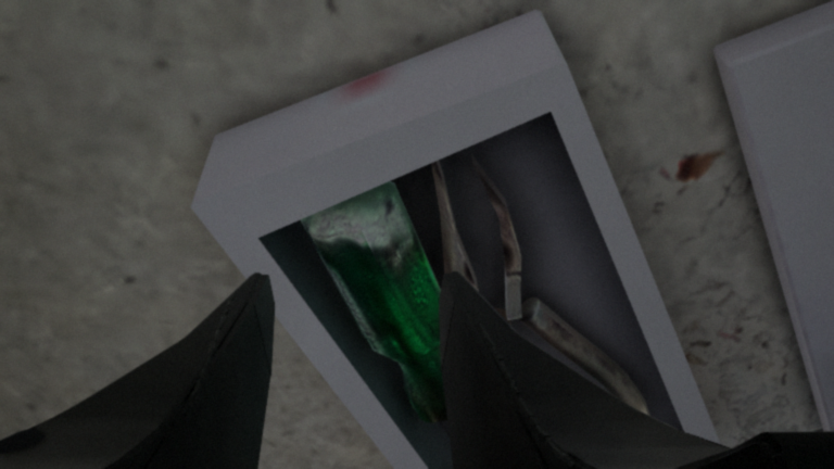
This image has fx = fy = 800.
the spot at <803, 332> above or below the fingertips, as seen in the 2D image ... below
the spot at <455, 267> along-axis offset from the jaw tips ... 4 centimeters
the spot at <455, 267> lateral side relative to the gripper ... right
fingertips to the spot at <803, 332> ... 18 centimeters
